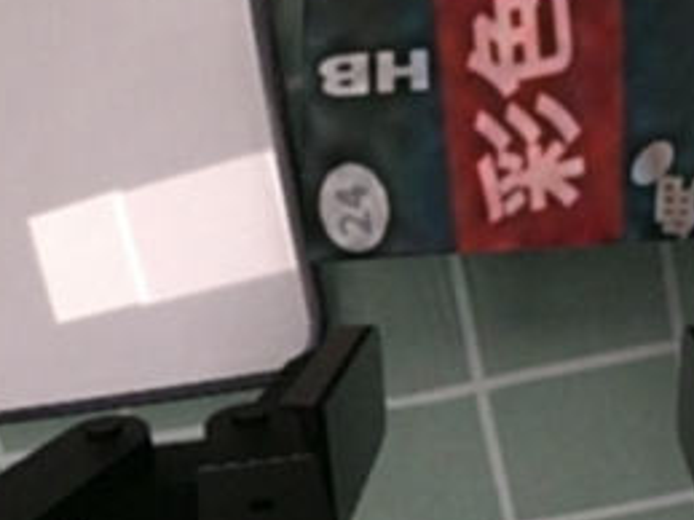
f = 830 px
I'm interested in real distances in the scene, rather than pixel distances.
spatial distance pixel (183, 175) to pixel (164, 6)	3.8 cm
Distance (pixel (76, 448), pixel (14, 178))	12.0 cm
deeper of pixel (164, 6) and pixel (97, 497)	Pixel (164, 6)
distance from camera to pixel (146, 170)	18.9 cm
